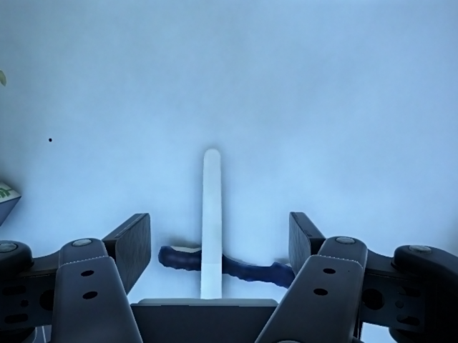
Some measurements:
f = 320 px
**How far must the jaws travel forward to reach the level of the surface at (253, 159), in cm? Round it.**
3 cm along the approach axis.

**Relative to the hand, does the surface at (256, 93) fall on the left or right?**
Right, judging by the image.

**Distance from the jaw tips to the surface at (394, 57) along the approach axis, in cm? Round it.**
4 cm ahead.

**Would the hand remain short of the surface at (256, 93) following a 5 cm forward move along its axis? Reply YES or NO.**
NO

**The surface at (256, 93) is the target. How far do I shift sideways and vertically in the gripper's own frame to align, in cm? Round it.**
Move 2 cm to the right and 7 cm up.

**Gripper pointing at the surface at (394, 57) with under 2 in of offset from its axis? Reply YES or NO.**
NO

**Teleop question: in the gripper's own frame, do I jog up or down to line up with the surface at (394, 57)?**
In gripper coordinates, the vertical direction toward the surface at (394, 57) is up.

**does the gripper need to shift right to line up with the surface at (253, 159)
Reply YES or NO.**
YES

